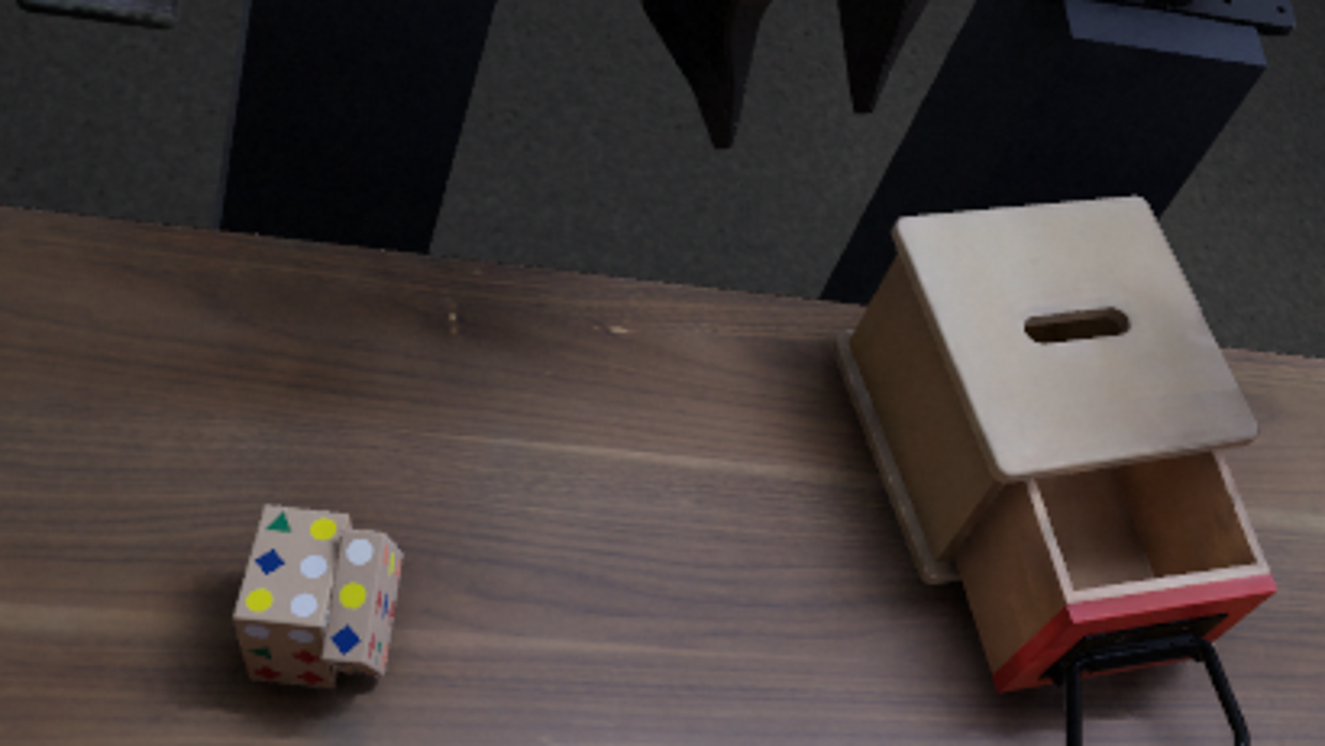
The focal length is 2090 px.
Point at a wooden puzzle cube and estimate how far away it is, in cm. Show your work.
Location: (311, 589)
Edges: (302, 684), (329, 511)
Apparent size = √((329 - 302)² + (684 - 511)²) = 175 px
Real size ≈ 7.6 cm
Depth = focal length × real size / apparent size = 2090 × 7.6 / 175 = 90.8 cm
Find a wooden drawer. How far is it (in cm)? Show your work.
Location: (1158, 586)
Edges: (982, 647), (1263, 603)
Apparent size = √((1263 - 982)² + (647 - 603)²) = 284 px
Real size ≈ 13.7 cm
Depth = focal length × real size / apparent size = 2090 × 13.7 / 284 = 100.8 cm
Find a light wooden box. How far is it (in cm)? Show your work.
Location: (1006, 369)
Edges: (863, 431), (1185, 279)
Apparent size = √((1185 - 863)² + (431 - 279)²) = 356 px
Real size ≈ 18.3 cm
Depth = focal length × real size / apparent size = 2090 × 18.3 / 356 = 107.4 cm
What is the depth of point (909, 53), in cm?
253.7
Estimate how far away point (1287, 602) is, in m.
1.112
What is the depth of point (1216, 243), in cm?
250.6
